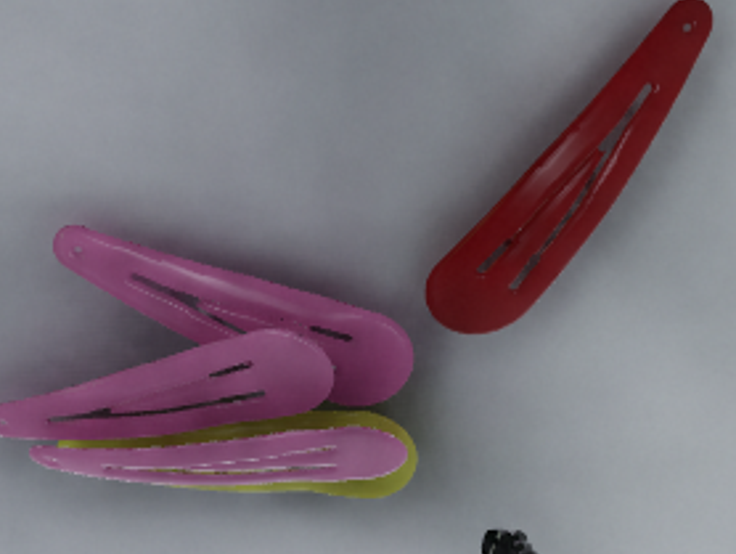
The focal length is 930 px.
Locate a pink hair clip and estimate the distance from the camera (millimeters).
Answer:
(144, 465), 106 millimeters

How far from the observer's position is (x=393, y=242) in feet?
0.359

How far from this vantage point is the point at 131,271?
0.102 m

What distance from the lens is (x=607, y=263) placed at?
0.376 ft

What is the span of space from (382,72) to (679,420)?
0.062m

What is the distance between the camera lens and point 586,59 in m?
0.102

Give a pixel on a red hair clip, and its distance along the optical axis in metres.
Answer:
(488, 314), 0.112 metres

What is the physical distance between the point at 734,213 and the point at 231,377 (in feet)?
0.200

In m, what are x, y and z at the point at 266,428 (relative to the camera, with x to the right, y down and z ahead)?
(-0.013, 0.018, 0.114)

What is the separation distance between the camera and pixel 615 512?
134 millimetres

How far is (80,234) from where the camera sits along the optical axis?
0.100 m

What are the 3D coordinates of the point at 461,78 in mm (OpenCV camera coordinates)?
(10, -22, 101)

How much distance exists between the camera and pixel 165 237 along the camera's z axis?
0.105 meters

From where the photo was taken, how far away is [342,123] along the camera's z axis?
3.99 inches
